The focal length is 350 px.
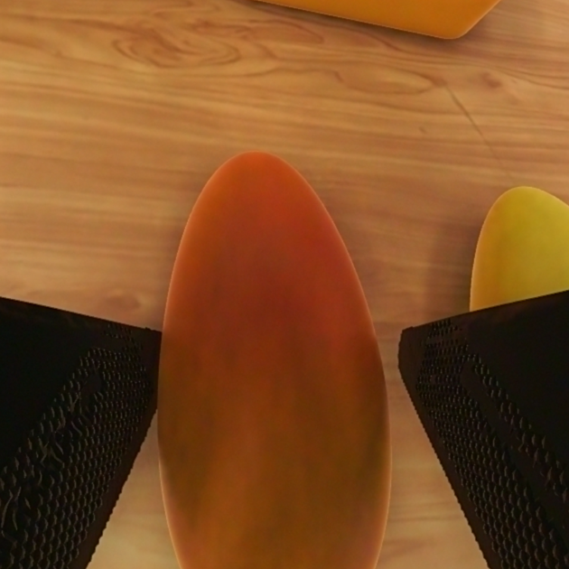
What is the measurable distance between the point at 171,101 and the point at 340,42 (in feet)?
0.26

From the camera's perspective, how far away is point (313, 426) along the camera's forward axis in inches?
2.51

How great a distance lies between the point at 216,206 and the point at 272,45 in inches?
3.97

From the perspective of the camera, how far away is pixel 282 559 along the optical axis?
59mm

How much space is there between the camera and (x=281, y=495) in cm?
6.0

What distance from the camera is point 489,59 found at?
0.540ft

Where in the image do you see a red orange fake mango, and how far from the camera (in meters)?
(269, 482), 0.060 meters

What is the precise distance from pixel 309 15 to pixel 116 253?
13.0 cm

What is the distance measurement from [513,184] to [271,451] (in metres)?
0.15

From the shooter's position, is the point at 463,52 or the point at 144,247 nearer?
the point at 144,247

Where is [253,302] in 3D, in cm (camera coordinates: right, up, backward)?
(-0.6, -0.4, -7.0)

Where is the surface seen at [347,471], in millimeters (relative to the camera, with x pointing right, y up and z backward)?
(12, -35, -64)

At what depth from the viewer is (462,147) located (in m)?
0.15

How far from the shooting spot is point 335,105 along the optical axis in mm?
142

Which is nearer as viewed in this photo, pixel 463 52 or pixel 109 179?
pixel 109 179

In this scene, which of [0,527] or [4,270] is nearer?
[0,527]

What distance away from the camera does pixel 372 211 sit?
133 millimetres

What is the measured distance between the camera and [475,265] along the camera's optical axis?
0.11m
